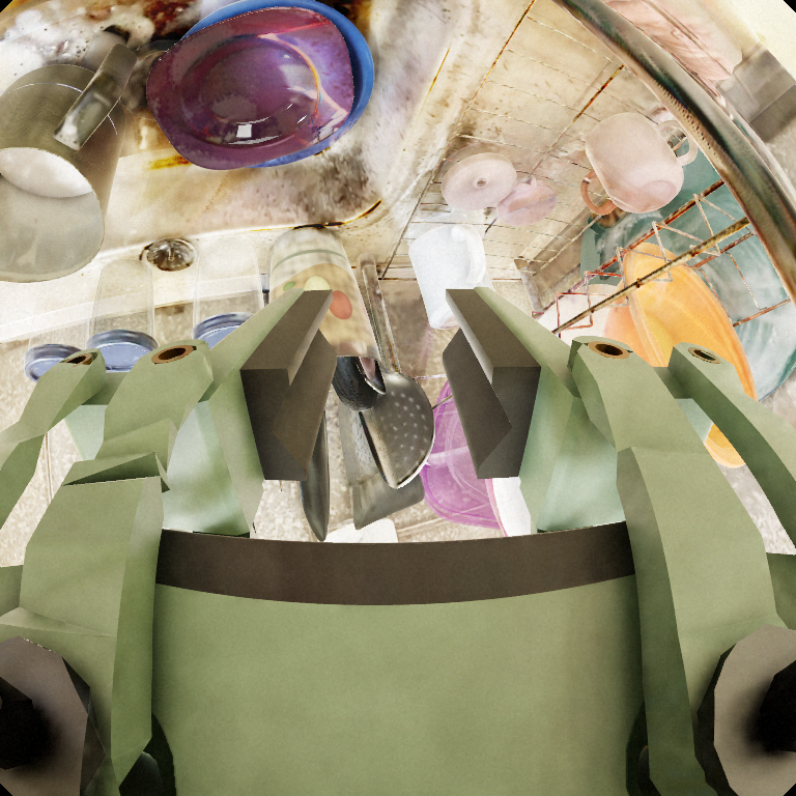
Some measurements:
Ignoring sideways offset, the purple bowl located at (228,116) is ahead of the fingertips along the gripper's axis by 0.30 m.
Ignoring sideways offset, the metal dish rack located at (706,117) is ahead of the fingertips along the gripper's axis by 0.01 m.
Ignoring sideways offset, the spot at pixel (233,116) is ahead of the fingertips along the gripper's axis by 0.31 m.
Ignoring sideways offset, the pink lid located at (520,211) is ahead of the fingertips along the gripper's axis by 0.32 m.
Ignoring sideways offset, the pink cup located at (618,147) is ahead of the fingertips along the gripper's axis by 0.21 m.
